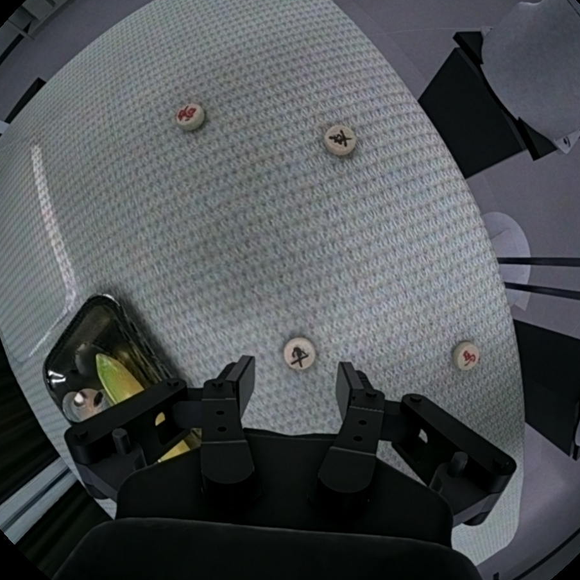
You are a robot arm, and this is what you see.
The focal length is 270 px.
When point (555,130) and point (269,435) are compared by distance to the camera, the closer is point (269,435).
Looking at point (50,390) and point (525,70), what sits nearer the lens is point (525,70).
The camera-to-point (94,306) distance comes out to 7.9 inches.
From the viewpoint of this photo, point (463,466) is 2.2 inches away.
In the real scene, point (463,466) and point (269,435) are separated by 2.4 inches, point to point.
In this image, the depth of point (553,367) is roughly 11.7 inches.
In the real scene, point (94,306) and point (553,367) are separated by 25.7 inches, point to point.
